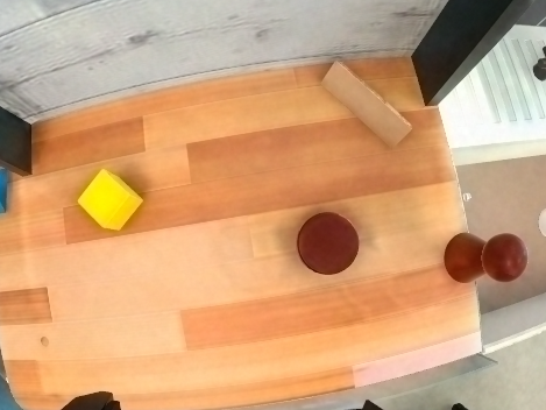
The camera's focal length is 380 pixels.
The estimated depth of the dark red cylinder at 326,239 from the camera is 25 centimetres.
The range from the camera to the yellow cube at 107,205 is 24 centimetres.
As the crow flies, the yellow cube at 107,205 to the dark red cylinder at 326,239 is 15 centimetres.
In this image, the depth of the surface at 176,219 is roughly 27 centimetres.
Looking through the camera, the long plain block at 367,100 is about 26 centimetres away.
